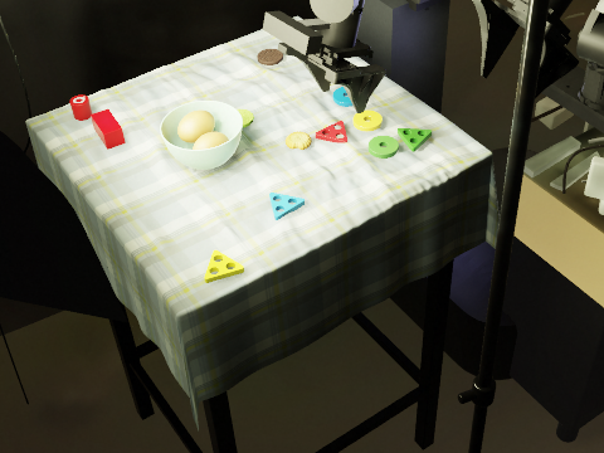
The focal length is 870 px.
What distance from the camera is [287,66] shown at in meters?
1.459

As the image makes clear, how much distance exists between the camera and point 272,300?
1.152 metres

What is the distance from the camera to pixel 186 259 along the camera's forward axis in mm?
1140

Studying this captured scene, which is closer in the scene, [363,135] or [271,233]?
[271,233]

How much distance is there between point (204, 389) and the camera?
1.175 meters

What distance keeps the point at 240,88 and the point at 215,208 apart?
0.942ft

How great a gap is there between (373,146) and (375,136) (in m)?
0.035

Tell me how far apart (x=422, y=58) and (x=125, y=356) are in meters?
0.833

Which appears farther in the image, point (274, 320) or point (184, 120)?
point (184, 120)

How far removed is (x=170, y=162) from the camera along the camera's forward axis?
128.3 cm

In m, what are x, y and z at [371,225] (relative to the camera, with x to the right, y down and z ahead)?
(0.096, -0.001, 1.192)

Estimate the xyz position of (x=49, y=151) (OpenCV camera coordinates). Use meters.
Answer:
(-0.380, -0.113, 1.326)

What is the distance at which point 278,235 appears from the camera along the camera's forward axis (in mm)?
1159

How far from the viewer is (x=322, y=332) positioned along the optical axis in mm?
1254

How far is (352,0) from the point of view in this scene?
109.8 centimetres

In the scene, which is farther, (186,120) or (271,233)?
(186,120)

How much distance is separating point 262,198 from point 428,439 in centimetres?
81.2

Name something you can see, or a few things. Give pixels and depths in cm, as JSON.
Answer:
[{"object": "green triangle", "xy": [412, 134], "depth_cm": 129.7}, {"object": "blue triangle", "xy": [274, 195], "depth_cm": 121.0}, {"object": "brown egg", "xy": [193, 127], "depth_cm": 126.1}, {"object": "red block", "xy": [107, 128], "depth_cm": 130.4}, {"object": "red triangle", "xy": [327, 137], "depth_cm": 130.1}, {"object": "yellow triangle", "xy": [222, 267], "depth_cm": 111.5}]
